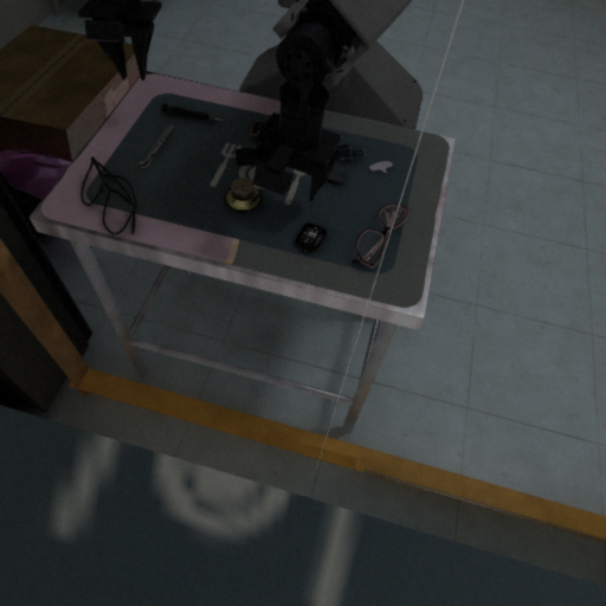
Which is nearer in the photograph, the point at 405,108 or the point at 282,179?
the point at 282,179

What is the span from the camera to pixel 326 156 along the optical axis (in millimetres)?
656

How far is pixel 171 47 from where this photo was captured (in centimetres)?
202.3

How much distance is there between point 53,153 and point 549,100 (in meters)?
1.822

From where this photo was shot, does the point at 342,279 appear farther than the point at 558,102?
No

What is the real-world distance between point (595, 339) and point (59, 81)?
1.671 metres

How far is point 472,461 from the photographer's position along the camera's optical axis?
3.858 ft

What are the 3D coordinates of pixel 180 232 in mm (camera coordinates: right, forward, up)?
(-182, 738, 104)

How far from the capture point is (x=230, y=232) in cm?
74.4

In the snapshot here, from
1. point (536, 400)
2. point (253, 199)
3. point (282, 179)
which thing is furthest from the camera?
point (536, 400)

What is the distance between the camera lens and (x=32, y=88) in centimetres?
137.9

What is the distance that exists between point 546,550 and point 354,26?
43.33 inches

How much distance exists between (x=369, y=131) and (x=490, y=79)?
1449mm

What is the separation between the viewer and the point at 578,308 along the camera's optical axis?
1.436m

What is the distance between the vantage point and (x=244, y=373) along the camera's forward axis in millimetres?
1072

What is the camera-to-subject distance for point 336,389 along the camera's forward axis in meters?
1.253

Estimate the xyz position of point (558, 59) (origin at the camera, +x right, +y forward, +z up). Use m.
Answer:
(1.101, 2.149, 1.050)
